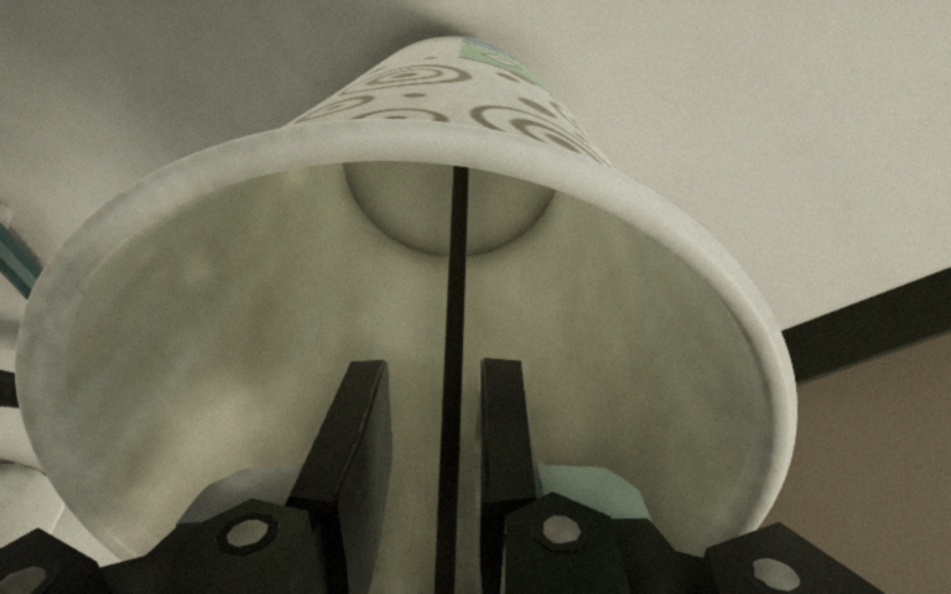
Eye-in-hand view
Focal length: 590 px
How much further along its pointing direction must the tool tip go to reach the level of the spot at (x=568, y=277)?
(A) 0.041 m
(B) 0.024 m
A
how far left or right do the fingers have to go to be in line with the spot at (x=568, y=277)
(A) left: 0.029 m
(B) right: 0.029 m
B
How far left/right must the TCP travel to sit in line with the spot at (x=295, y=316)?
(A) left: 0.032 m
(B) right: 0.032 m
A
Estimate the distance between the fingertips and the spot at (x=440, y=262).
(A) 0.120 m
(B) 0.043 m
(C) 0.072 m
C
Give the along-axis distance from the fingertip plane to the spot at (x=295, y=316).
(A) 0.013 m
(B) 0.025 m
B
